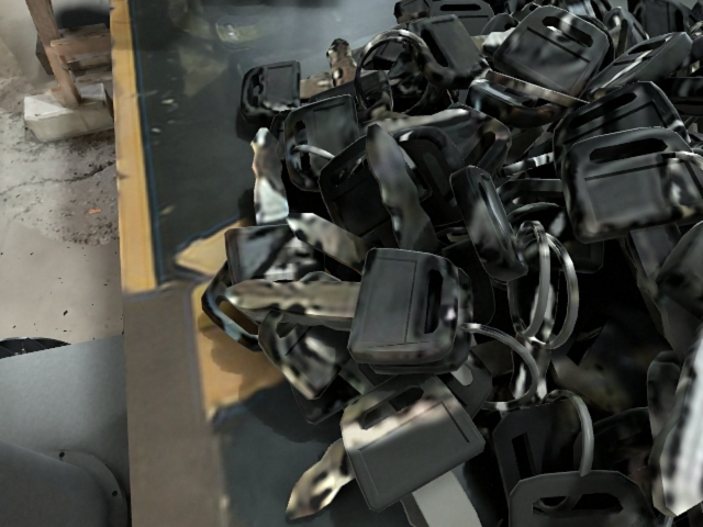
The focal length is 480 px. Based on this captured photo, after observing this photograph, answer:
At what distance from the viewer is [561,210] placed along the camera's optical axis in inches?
4.30

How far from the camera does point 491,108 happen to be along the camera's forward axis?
129 millimetres

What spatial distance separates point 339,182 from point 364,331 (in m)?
0.045

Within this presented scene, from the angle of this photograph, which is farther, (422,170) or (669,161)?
(422,170)

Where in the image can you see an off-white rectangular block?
(43,112)

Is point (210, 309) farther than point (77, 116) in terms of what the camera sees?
No

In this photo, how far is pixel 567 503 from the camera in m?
0.088

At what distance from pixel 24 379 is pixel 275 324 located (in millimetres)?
718

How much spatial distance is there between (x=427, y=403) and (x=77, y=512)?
0.550m

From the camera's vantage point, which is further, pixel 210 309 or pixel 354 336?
pixel 210 309

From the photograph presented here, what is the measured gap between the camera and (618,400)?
10.0 cm

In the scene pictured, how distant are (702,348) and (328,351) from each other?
0.225ft

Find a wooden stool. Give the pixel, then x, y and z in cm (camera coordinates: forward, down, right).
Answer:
[100, 42], at (115.7, -53.4, -60.5)

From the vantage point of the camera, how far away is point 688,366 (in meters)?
0.073

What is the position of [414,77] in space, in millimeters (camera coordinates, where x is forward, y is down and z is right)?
(154, -60, 20)

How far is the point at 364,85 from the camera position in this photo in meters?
0.149

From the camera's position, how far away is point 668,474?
0.211 feet

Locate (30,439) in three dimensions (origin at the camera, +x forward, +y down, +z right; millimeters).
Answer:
(619, 227, -415)

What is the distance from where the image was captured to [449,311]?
96 millimetres
